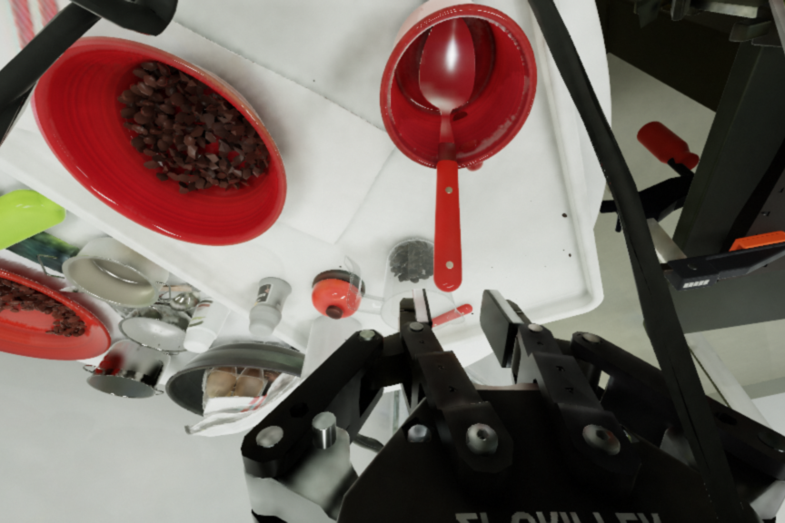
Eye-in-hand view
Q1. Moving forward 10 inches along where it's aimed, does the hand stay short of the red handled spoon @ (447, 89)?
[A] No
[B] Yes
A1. A

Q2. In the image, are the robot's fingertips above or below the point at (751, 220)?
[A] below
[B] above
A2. A

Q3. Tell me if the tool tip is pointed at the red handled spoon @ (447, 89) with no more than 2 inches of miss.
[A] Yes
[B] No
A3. B

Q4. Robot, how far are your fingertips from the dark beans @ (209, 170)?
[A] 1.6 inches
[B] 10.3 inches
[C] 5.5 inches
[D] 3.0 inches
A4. B

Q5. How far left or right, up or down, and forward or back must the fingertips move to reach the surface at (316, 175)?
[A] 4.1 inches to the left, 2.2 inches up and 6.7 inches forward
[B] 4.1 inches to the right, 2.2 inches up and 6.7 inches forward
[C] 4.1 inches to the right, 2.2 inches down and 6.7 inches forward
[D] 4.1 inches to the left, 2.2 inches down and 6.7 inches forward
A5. A

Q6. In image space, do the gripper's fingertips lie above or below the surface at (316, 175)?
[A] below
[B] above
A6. A

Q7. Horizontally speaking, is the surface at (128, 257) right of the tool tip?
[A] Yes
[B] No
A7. B

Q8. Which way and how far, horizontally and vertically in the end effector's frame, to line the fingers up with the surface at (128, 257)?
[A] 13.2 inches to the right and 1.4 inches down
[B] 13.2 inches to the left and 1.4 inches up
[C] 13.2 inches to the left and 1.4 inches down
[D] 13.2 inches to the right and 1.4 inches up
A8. C

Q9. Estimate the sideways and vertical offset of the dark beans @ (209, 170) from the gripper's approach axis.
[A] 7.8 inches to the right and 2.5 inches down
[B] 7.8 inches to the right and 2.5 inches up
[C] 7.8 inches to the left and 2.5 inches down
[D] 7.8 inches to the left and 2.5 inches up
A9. D

